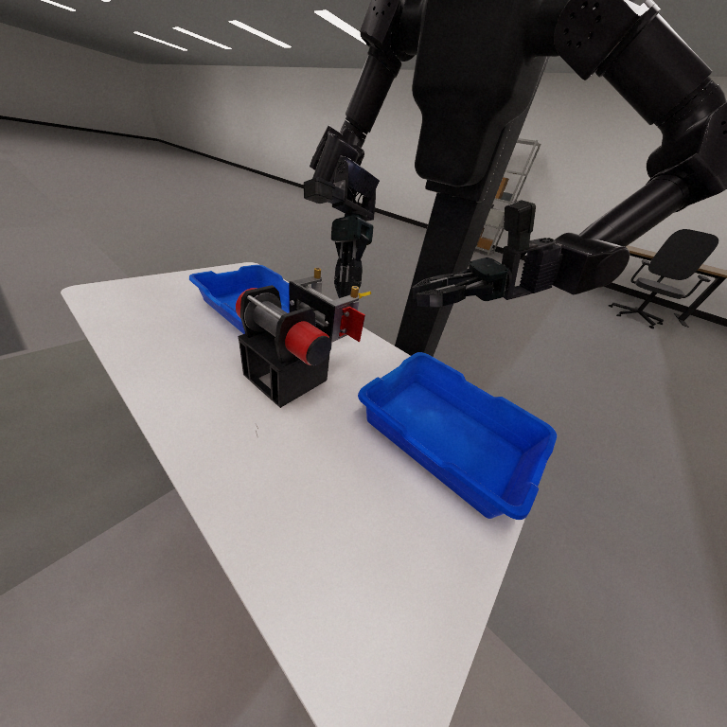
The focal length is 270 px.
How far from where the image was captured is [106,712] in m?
0.67

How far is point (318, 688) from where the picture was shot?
276mm

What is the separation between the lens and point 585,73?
1.679ft

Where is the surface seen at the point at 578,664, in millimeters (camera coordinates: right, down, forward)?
(693, 967, 883)

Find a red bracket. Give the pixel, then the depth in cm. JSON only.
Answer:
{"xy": [356, 320], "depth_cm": 55.4}

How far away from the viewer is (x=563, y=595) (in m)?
1.03

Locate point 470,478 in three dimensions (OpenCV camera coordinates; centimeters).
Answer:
(15.9, 17.0, 40.5)

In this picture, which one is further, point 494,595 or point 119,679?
point 119,679

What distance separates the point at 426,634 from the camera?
321 millimetres

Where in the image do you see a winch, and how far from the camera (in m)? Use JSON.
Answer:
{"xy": [279, 343], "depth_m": 0.468}

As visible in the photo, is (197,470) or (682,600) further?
(682,600)

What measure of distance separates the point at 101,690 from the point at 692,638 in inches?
73.87

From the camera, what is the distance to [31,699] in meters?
0.67

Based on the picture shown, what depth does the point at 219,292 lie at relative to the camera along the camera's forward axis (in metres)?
0.85

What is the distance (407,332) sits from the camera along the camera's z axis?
48.64 inches

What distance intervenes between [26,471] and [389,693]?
5.063 feet

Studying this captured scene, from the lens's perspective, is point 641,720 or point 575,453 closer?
point 641,720

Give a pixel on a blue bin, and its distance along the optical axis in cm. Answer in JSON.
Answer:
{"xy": [489, 452], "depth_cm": 54.6}

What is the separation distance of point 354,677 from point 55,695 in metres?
0.98

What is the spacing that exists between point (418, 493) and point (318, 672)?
0.24 metres
